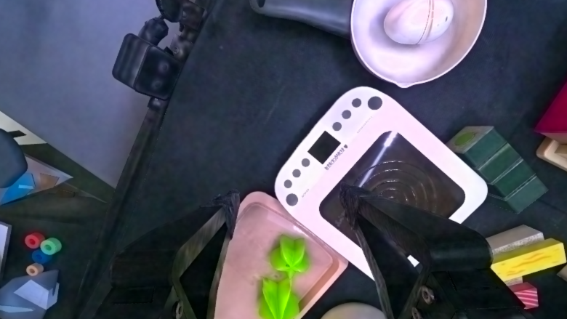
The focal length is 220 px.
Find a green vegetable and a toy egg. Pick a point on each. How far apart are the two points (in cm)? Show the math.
Green vegetable: pixel (290, 257), depth ≈ 25.1 cm
Toy egg: pixel (416, 24), depth ≈ 19.6 cm
Gap across the image ≈ 25.0 cm
Depth gap = 25.1 − 19.6 = 5.5 cm
Straight-line distance = √(gap across the image² + depth gap²) = √(25.0² + 5.5²) = 25.6 cm
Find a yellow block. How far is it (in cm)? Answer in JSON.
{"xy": [506, 261], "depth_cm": 24.1}
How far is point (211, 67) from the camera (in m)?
0.24
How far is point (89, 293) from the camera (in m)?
0.31
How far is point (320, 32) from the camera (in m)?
0.23
